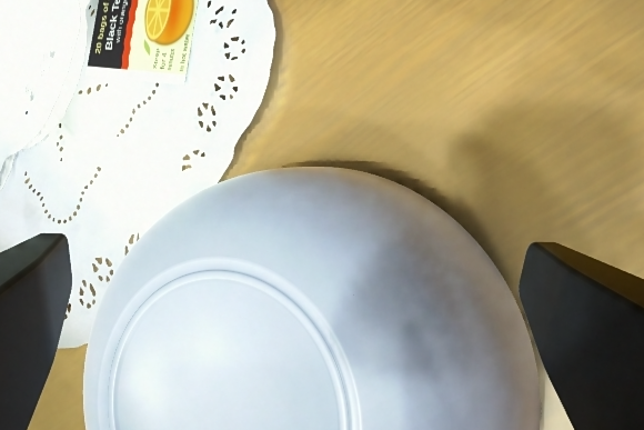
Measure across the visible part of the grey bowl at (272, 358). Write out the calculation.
Physical size ≈ 14.9 cm
Opposite edges: (84, 370), (537, 370)
Size in pixels = 537 - 84 = 453 px
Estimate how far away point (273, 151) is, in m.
0.277
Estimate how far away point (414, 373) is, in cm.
18.3
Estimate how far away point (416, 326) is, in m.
0.187
